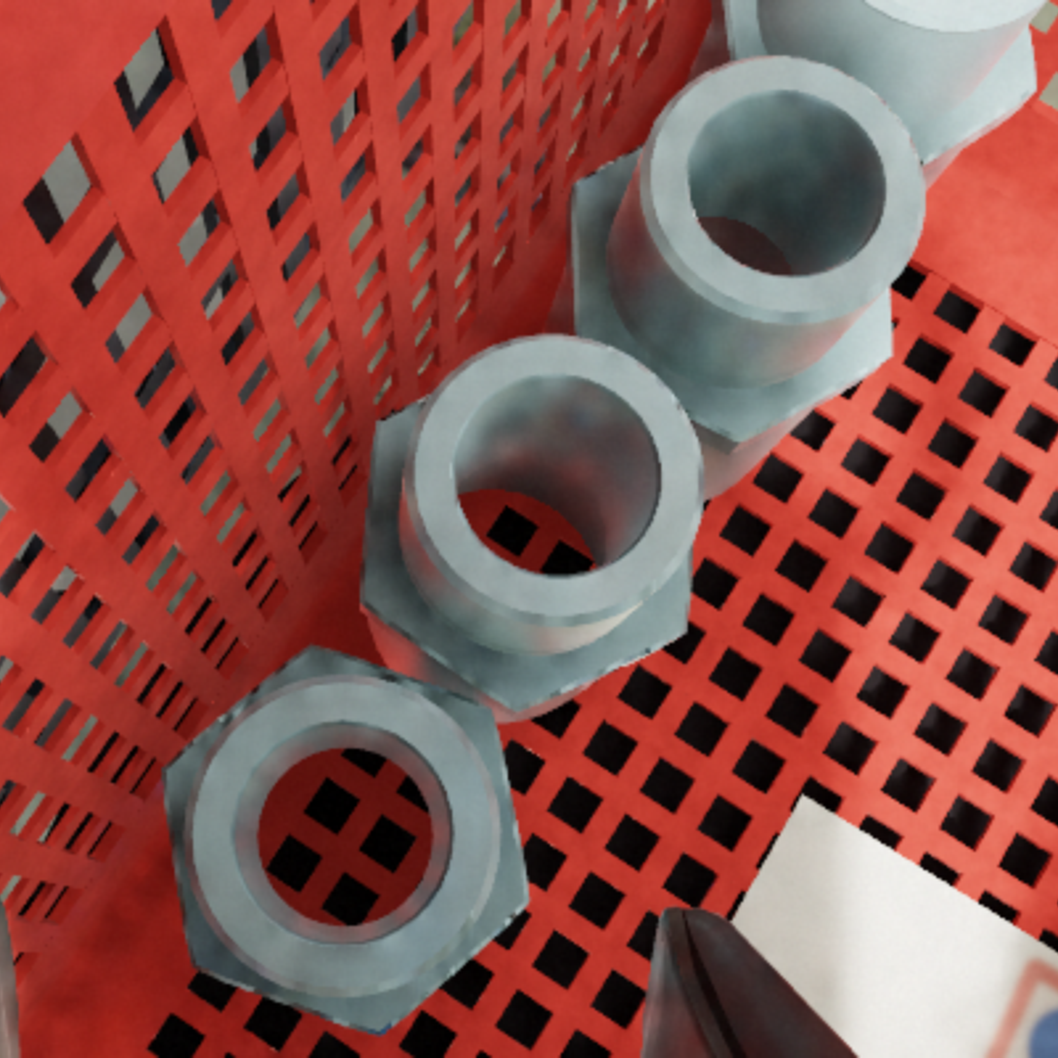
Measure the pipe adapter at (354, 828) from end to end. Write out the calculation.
Real span ≈ 3.5 cm
Endpoints: (197, 970), (488, 708)
Apparent span = √((488 - 197)² + (970 - 708)²) = 392 px
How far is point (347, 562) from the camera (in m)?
0.186
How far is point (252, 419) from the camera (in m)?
0.132
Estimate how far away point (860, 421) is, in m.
0.194
